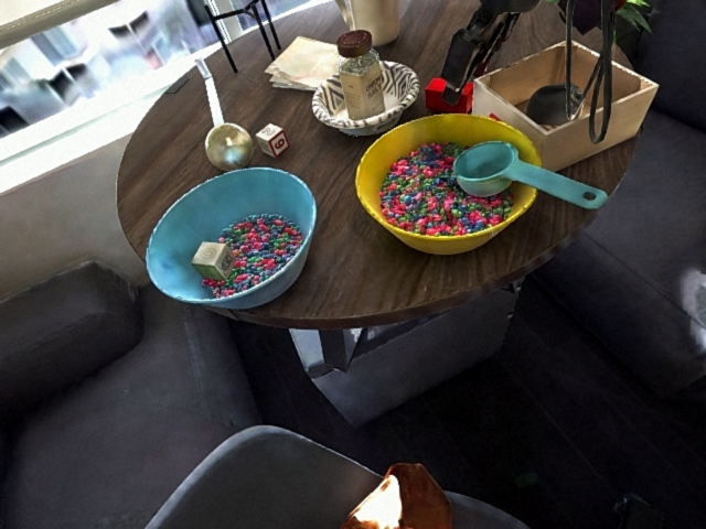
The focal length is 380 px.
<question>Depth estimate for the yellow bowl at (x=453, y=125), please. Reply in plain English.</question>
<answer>I'd say 42.1 cm.</answer>
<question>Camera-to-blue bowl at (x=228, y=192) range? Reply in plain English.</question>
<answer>Depth: 44.1 cm.</answer>
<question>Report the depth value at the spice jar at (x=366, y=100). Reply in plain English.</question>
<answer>The depth is 50.5 cm.</answer>
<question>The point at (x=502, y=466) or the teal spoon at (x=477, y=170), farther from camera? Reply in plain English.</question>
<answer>The point at (x=502, y=466) is more distant.</answer>
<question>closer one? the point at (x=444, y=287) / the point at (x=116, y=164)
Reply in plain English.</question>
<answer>The nearer one is the point at (x=444, y=287).</answer>
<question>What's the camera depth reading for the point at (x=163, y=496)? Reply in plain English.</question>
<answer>The depth is 92.2 cm.</answer>
